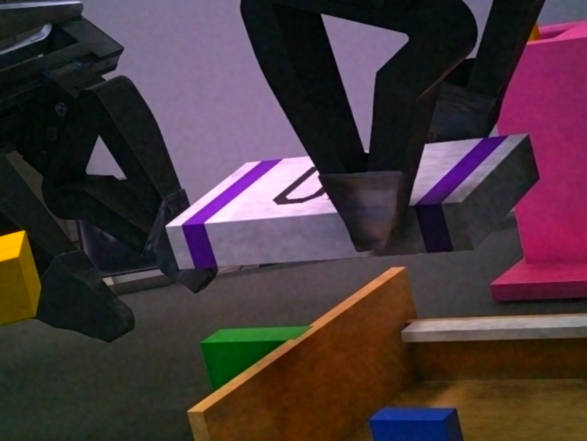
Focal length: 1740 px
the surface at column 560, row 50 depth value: 64.2 cm.
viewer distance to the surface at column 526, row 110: 65.8 cm.
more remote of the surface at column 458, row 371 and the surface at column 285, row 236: The surface at column 458, row 371.
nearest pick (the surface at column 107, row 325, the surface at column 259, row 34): The surface at column 259, row 34.
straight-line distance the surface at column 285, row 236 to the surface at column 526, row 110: 20.3 cm.
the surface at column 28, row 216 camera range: 55.0 cm.
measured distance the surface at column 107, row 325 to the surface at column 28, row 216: 4.3 cm.
